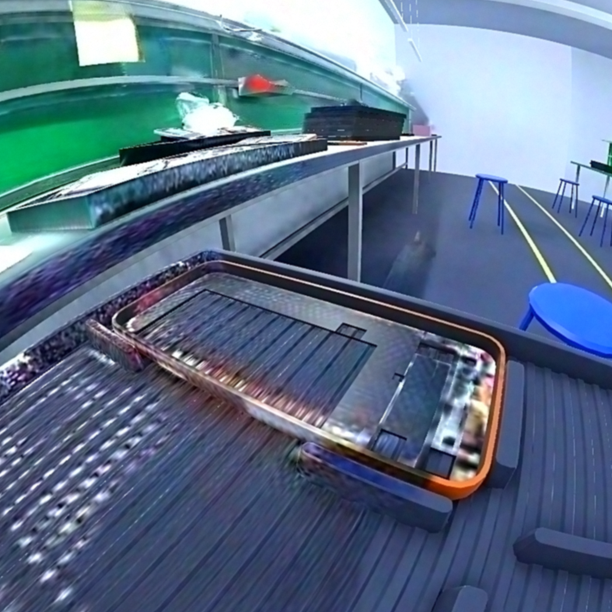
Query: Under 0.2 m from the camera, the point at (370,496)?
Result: yes
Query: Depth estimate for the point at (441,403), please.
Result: The point at (441,403) sits about 0.107 m away.
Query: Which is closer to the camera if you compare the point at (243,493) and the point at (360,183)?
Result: I'd say the point at (243,493).
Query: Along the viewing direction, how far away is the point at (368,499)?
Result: 0.076 m, roughly.
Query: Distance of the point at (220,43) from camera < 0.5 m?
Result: no
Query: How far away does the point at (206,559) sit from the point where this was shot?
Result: Close to 0.064 m.
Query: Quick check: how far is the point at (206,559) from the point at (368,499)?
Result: I get 0.045 m.
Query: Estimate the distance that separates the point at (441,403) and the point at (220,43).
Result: They're about 1.474 m apart.
